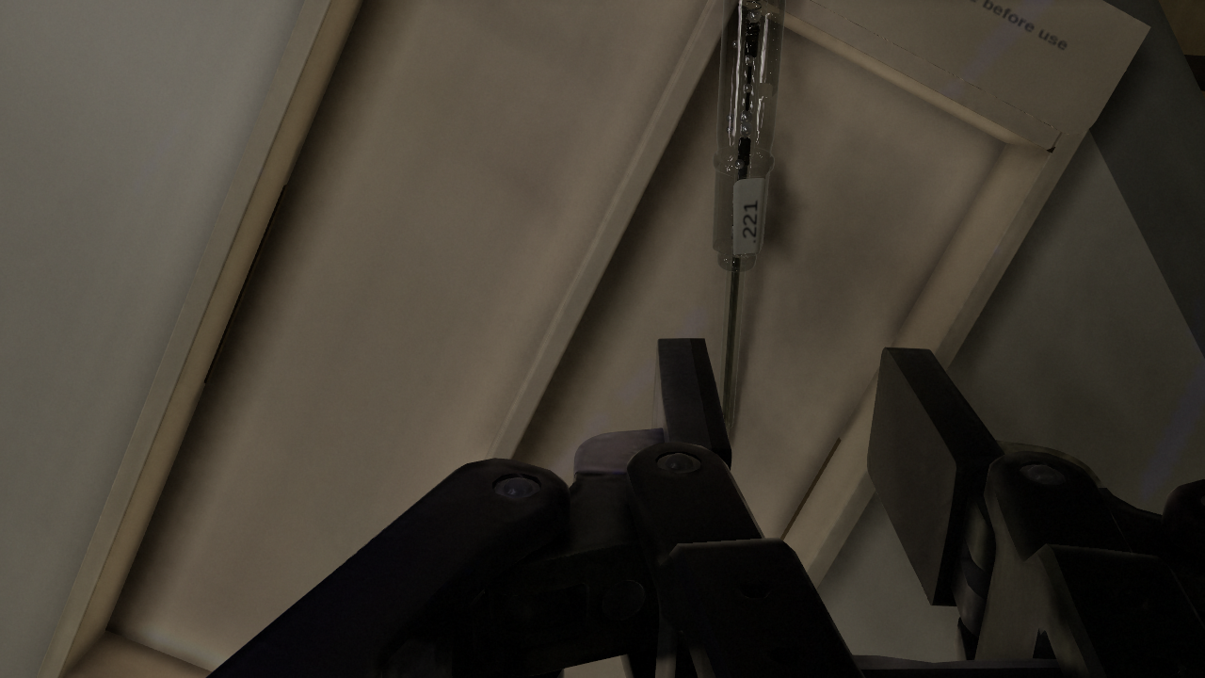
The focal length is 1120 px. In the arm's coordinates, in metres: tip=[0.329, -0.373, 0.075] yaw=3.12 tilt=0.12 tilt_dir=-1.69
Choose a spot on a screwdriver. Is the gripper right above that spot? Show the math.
Screwdriver: pixel (762, 63)
Spot straight below the gripper: (690, 235)
Error right in the image ≈ 0.010 m
Error up in the image ≈ 0.047 m
Image right, in the arm's axes = (cos(yaw), sin(yaw)) = (cos(3.12), sin(3.12)) = (-1.000, 0.022)
Image up, in the arm's axes = (-sin(yaw), cos(yaw)) = (-0.022, -1.000)
Move = error right × image right + error up × image up = 0.010 × (-1.000, 0.022) + 0.047 × (-0.022, -1.000) = (-0.011, -0.047) m
New position = tip + move = (0.329, -0.373) + (-0.011, -0.047) = (0.318, -0.420) m
Distance to move = √((-0.011)² + (-0.047)²) = 0.048 m
Lined up (within 0.02 m)? 0.048 ≥ 0.02, so no
